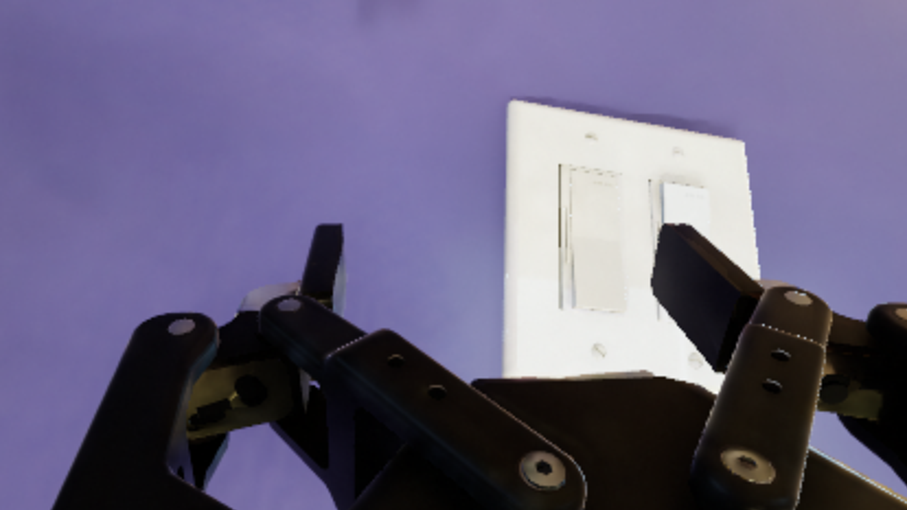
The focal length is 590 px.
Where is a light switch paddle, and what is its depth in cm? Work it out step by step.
Location: (599, 222)
Edges: (595, 173), (599, 310)
Size in the image = √((599 − 595)² + (310 − 173)²) = 137 px
Actual size ≈ 6.3 cm
Depth = focal length × actual size / size in the image = 590 × 6.3 / 137 = 27.1 cm
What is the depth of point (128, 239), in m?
0.21
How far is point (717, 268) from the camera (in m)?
0.13
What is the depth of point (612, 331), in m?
0.25
